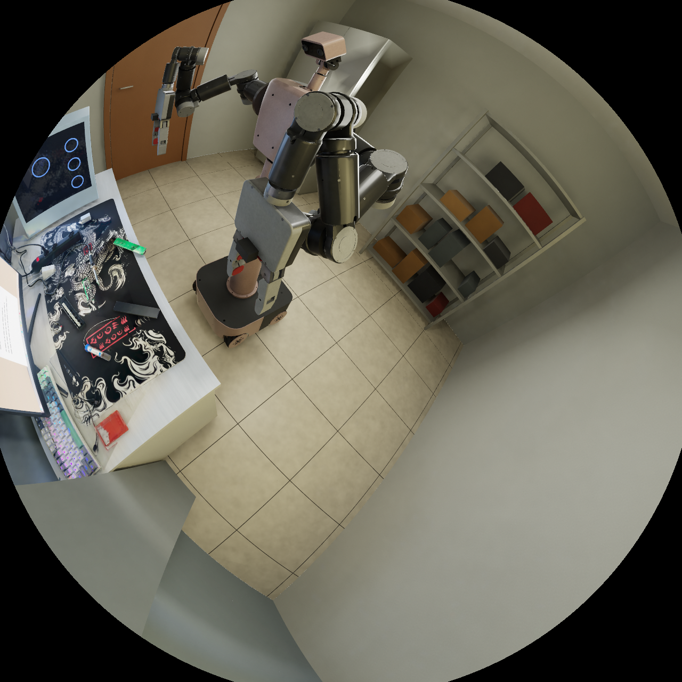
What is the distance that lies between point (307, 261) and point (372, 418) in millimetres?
1365

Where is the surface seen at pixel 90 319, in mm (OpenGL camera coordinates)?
(-775, 67, -478)

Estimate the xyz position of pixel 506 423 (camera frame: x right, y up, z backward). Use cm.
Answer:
(90.7, -45.3, -108.1)

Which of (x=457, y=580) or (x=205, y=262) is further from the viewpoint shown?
(x=205, y=262)

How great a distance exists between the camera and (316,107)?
19.9 centimetres

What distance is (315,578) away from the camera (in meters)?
0.920

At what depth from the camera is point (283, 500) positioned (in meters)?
1.194

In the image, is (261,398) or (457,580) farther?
(261,398)

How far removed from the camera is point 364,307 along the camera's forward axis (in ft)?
6.827

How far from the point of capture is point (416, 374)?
2060 millimetres

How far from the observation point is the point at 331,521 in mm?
1246

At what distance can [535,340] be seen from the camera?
1.445 meters

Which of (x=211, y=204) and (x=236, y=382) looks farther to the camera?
(x=211, y=204)

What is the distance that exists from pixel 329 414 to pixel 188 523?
1120 mm

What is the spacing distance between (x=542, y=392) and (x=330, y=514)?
1436mm

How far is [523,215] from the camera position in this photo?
1292 millimetres

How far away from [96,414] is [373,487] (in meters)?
1.596

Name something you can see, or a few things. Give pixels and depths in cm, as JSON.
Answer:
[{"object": "red plastic case", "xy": [110, 430], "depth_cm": 41.8}, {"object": "black dragon desk mat", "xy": [150, 355], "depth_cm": 55.6}]
